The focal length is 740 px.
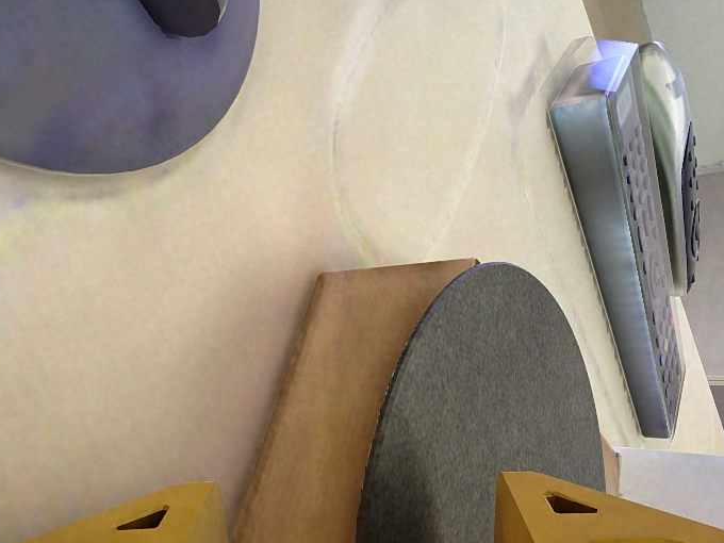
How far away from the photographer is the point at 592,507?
0.260ft

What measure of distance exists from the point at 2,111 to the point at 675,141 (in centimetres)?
31.6

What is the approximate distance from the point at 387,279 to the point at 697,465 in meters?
0.163

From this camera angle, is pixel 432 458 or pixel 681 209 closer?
pixel 432 458

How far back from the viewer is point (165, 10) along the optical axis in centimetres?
10.9

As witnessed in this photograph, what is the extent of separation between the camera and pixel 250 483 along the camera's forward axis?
5.08 inches

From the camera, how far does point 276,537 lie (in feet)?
0.393

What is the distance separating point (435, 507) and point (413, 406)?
1.6 cm

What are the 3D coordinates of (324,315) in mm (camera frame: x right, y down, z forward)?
(-7, 9, 143)

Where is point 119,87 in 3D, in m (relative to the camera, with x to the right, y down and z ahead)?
(-0.035, -0.026, 0.106)

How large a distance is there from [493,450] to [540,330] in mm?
31

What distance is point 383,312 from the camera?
0.135 meters

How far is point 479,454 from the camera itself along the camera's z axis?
11.8cm

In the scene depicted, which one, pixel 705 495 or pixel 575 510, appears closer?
pixel 575 510

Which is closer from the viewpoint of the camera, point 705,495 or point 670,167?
point 705,495

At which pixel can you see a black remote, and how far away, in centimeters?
(613, 199), 27.7 centimeters

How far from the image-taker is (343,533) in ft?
0.372

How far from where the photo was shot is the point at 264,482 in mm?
127
